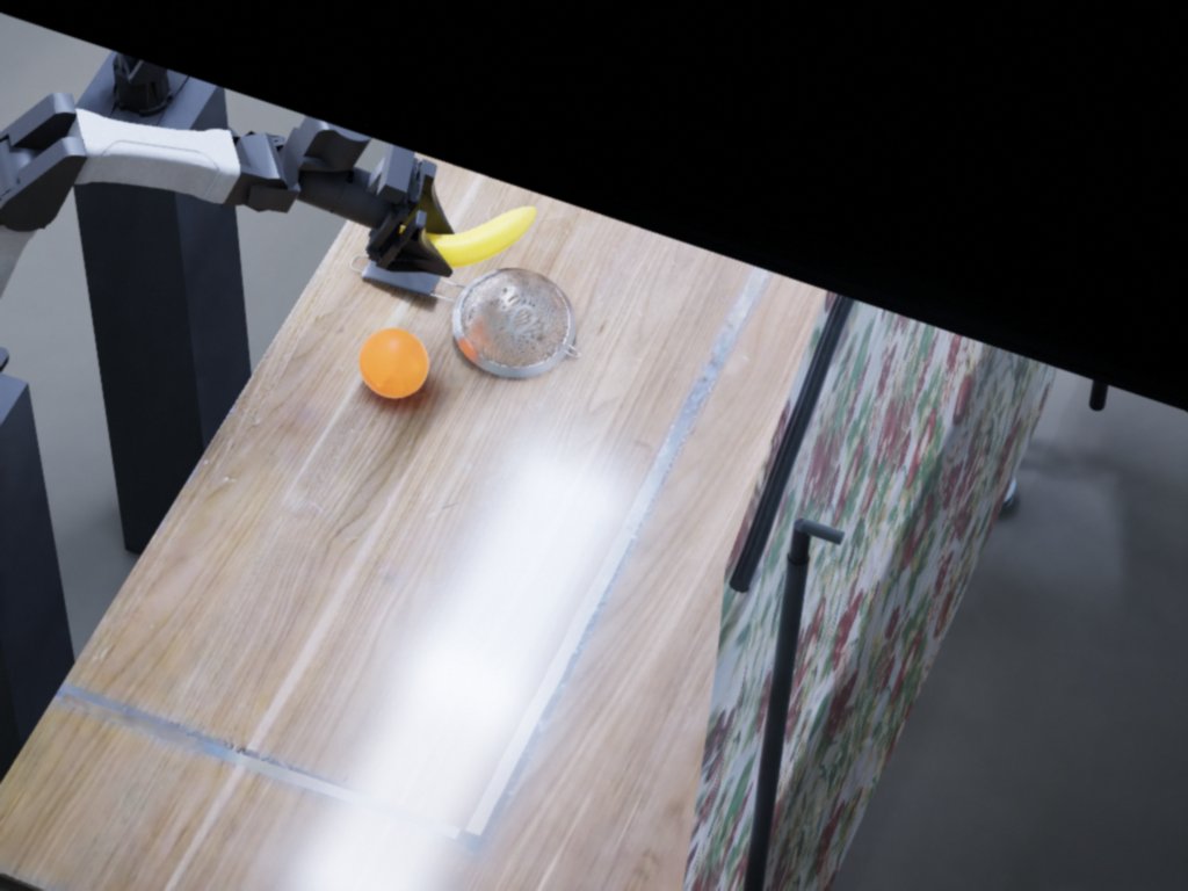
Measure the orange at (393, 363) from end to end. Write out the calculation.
Actual size ≈ 7.8 cm
Edges: (358, 363), (428, 363)
Size in pixels = 428 - 358 = 70 px
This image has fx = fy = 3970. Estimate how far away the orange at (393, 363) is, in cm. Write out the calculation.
Distance = focal length · actual size / size in pixels = 3970 · 7.8 / 70 = 442.4 cm
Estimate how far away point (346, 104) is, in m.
2.60
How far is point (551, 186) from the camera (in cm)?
257.6
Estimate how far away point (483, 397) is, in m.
4.43
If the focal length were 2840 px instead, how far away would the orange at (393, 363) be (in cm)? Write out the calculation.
Distance = focal length · actual size / size in pixels = 2840 · 7.8 / 70 = 316.5 cm
